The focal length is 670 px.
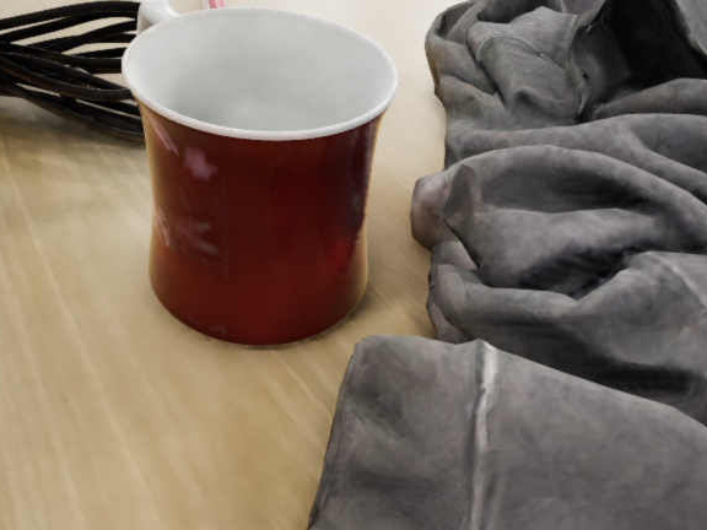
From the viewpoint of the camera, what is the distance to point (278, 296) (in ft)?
0.782

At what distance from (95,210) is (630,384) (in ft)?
0.757

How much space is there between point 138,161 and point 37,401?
0.481 feet

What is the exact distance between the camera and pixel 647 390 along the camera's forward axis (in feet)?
0.686

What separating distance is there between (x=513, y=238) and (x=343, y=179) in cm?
6.0

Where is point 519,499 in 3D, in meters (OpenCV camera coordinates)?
(0.046, 0.065, 0.186)

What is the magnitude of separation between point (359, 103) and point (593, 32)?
0.118 metres

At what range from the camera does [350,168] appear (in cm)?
21.9

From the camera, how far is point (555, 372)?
192 millimetres

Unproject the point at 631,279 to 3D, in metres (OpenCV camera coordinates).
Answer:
(0.083, 0.004, 0.204)

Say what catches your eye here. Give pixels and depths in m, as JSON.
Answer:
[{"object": "red cup", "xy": [271, 210], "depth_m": 0.214}]

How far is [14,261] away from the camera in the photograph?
27.0 cm

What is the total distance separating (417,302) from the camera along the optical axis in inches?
10.99

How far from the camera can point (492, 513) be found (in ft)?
0.616

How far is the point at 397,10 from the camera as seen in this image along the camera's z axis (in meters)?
0.511

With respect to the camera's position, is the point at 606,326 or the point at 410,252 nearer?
the point at 606,326

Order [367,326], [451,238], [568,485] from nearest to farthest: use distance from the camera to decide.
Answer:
[568,485], [367,326], [451,238]

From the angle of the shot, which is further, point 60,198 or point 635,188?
point 60,198
